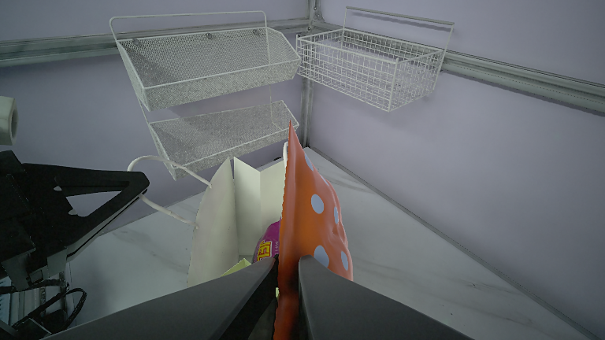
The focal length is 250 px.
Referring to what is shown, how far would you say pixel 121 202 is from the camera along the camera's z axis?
0.206 meters

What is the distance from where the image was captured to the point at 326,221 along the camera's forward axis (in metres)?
0.111

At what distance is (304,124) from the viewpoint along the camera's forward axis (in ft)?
2.877

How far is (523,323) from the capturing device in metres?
0.465

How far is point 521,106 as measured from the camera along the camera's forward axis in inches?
16.57

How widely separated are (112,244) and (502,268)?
877mm

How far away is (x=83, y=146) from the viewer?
0.526 m

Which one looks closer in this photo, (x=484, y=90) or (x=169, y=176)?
(x=484, y=90)

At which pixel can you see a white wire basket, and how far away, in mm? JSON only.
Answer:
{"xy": [409, 16], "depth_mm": 477}

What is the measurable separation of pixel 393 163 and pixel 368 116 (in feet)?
0.467

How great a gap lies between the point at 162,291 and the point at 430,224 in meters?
0.641

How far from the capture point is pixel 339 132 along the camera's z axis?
785 mm

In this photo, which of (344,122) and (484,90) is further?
(344,122)

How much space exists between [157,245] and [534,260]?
2.590 feet

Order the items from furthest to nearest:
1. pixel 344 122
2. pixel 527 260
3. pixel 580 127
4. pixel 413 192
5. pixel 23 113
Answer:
pixel 344 122 → pixel 413 192 → pixel 527 260 → pixel 23 113 → pixel 580 127

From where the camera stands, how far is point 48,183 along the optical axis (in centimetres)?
17.5

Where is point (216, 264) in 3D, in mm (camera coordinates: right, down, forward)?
(-124, 137, 359)

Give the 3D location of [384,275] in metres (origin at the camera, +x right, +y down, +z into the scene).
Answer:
(0.173, 0.225, 0.529)
